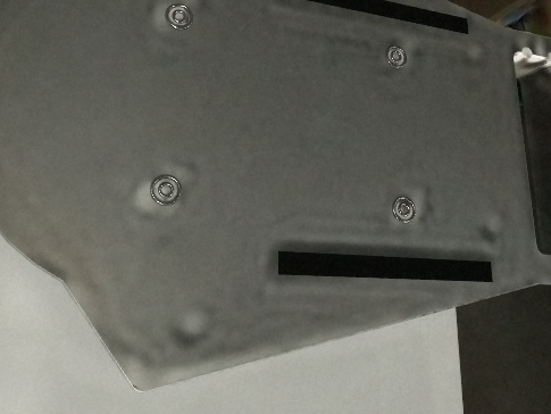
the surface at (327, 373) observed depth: 7 inches
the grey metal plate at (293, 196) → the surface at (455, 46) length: 4 inches
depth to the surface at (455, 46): 7 inches
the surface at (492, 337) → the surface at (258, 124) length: 48 inches
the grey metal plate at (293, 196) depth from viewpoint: 6 inches
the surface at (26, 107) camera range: 4 inches
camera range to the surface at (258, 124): 6 inches
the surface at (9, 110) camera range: 4 inches
